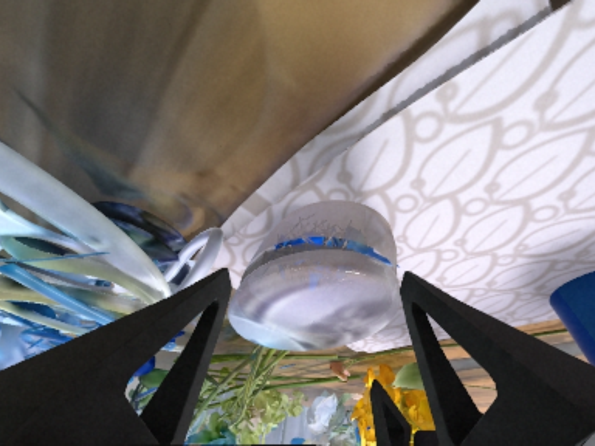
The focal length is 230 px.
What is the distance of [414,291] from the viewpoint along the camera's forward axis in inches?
3.80

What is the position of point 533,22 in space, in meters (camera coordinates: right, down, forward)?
(0.086, -0.072, 0.072)

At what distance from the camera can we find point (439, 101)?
0.300 feet

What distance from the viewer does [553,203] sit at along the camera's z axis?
0.112 m

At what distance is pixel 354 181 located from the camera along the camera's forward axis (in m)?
0.127

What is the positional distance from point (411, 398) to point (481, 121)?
19.60 inches

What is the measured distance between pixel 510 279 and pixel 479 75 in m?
0.164

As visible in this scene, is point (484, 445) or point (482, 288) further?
point (482, 288)

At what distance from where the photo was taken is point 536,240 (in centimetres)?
13.2

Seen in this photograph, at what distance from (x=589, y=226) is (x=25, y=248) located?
0.286m

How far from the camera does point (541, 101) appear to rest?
83mm

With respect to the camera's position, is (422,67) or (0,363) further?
(0,363)

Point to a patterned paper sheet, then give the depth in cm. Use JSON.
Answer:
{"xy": [405, 89], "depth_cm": 9.5}

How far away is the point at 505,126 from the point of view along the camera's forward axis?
9.2cm

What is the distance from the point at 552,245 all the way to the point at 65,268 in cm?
26.6

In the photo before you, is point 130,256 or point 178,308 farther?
point 130,256

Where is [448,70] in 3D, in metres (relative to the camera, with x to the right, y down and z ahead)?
(0.064, -0.063, 0.087)

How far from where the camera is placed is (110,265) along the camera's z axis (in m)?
0.117
